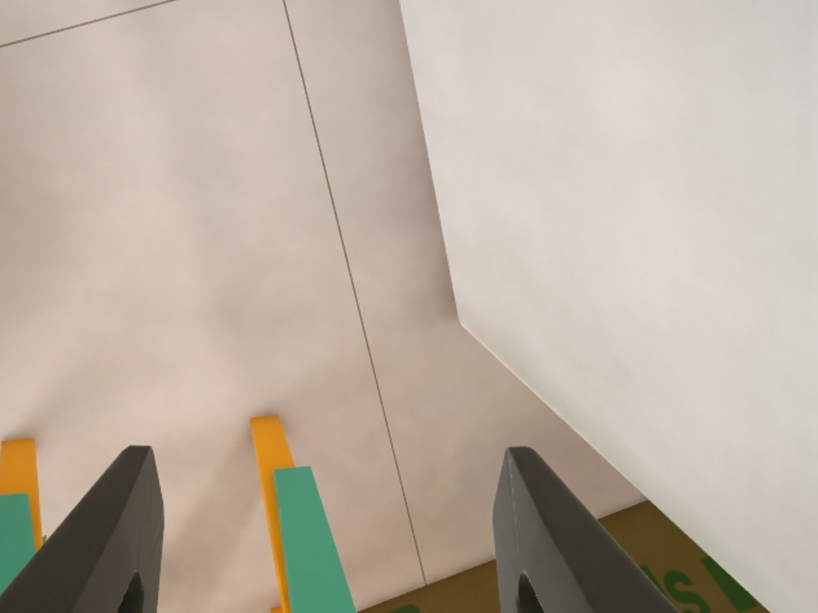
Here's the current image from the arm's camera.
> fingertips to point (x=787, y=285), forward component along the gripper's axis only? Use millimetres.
It's 303 millimetres.
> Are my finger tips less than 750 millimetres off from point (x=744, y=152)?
yes
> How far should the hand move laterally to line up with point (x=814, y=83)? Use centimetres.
For point (x=814, y=83): 23.4 centimetres to the right.
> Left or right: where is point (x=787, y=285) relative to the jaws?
It's right for point (x=787, y=285).
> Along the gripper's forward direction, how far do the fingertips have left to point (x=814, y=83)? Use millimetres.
Still 315 millimetres.
